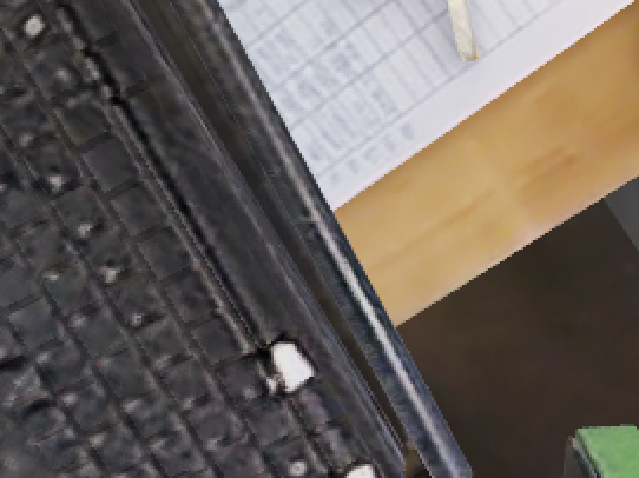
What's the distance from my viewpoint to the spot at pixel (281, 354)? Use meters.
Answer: Around 0.426m.
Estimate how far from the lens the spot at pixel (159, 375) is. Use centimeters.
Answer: Its depth is about 43.1cm.
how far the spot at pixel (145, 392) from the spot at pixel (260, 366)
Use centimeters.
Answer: Close to 4.5cm.
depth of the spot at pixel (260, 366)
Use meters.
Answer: The camera is 0.430m from the spot at pixel (260, 366).
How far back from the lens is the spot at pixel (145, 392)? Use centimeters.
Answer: 43.3cm from the camera.
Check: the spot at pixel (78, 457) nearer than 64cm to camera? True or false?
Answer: True.
